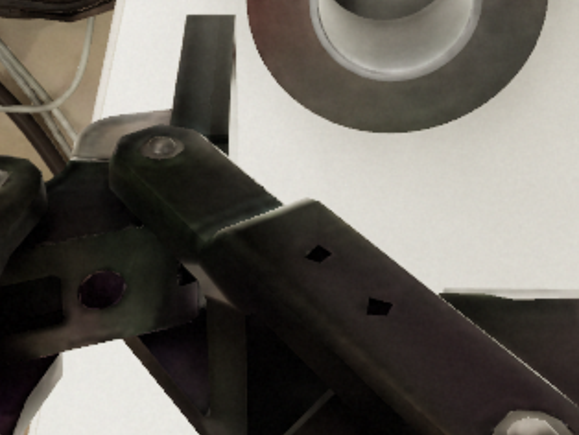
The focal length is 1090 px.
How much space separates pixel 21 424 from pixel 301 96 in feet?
0.295

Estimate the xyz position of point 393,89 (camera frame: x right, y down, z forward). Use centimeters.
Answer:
(1.9, -2.3, 19.2)

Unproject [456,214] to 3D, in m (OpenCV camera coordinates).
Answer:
(0.036, -0.001, 0.235)

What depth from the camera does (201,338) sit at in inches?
5.09

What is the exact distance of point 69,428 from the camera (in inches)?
10.56

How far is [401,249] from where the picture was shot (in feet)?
0.789

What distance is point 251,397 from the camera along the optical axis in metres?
0.108

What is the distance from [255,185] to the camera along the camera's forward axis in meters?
0.115

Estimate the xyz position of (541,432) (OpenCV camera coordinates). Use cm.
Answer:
(1.8, 1.5, 7.9)

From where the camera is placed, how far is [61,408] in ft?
0.868

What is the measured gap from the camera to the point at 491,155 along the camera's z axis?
228 mm

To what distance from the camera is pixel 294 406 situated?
0.112 m

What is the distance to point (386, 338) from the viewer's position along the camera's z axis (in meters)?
0.089

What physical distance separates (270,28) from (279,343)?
9.1cm
